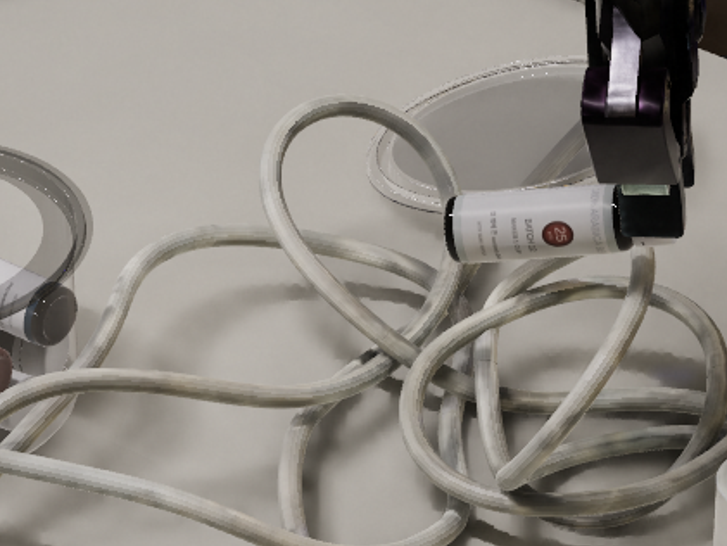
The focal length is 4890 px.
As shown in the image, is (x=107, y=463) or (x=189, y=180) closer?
(x=107, y=463)

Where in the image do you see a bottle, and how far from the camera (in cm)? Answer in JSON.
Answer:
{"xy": [531, 227], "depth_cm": 167.8}

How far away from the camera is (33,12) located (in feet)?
6.632

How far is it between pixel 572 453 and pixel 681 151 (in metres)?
0.166

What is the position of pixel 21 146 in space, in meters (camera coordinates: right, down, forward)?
(-0.136, -0.050, 1.942)

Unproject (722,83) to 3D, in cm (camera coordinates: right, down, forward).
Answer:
(14.3, -7.5, 195.6)

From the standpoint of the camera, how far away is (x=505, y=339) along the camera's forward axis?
1823 mm

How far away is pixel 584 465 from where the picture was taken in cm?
175.9

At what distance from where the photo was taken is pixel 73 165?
192.9cm

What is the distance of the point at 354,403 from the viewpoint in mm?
1795

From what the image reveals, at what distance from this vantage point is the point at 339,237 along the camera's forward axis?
1.835 m

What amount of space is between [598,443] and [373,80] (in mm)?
267

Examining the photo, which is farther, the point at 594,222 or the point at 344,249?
the point at 344,249

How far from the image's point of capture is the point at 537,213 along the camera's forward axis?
5.505ft

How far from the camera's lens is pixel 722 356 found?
68.83 inches

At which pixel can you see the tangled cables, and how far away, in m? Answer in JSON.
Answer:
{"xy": [598, 514], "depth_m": 1.702}

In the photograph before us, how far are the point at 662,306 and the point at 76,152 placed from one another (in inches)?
11.02

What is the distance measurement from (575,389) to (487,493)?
59mm
